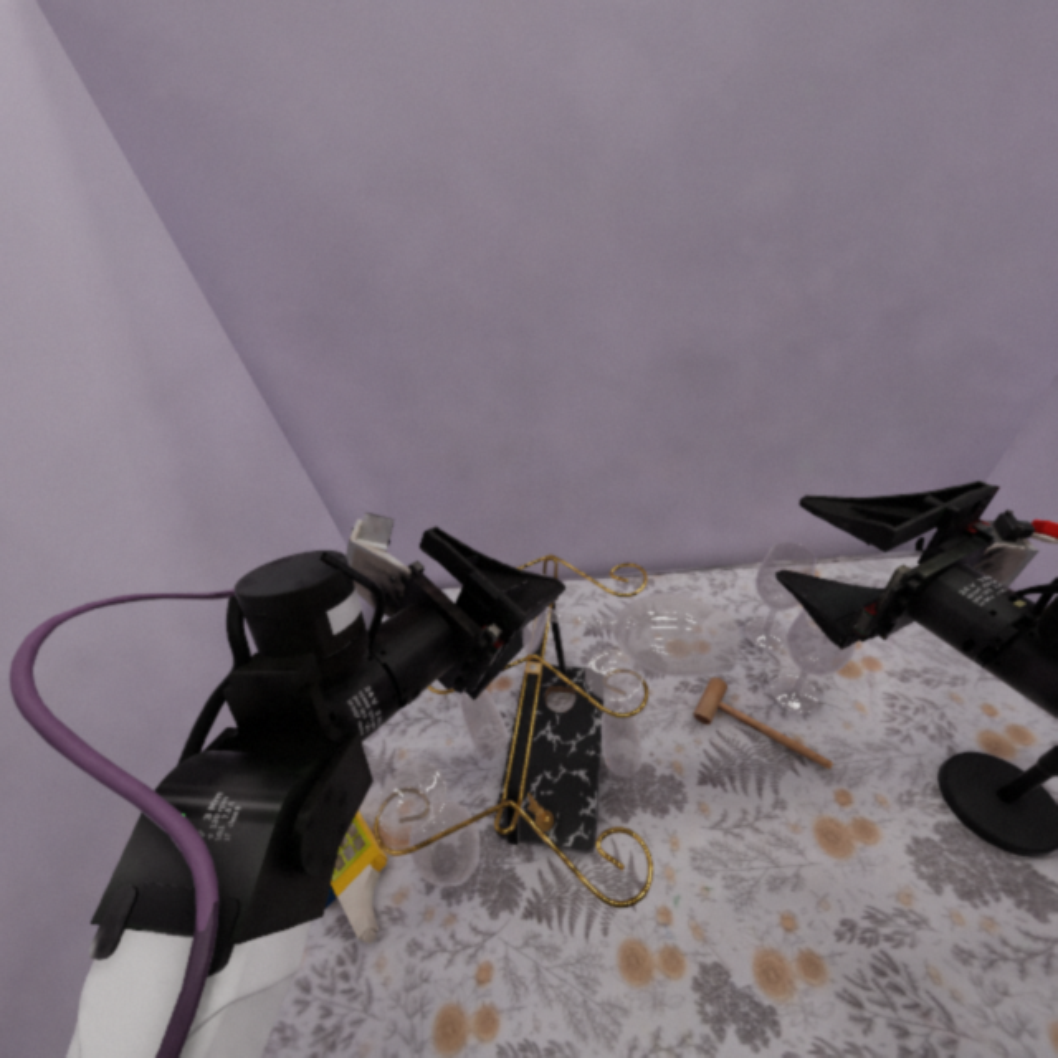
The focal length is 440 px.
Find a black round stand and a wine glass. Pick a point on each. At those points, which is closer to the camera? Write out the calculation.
Black round stand: at (1000, 815), depth ~ 53.9 cm
Wine glass: at (675, 632), depth ~ 39.1 cm
Compare the depths: 39.1 < 53.9
Answer: wine glass
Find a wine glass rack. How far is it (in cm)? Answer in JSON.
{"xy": [544, 754], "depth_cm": 67.1}
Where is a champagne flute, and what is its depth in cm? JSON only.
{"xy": [480, 724], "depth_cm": 57.7}
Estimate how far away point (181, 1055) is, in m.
0.15
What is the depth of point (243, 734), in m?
0.23
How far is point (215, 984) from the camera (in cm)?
15.7
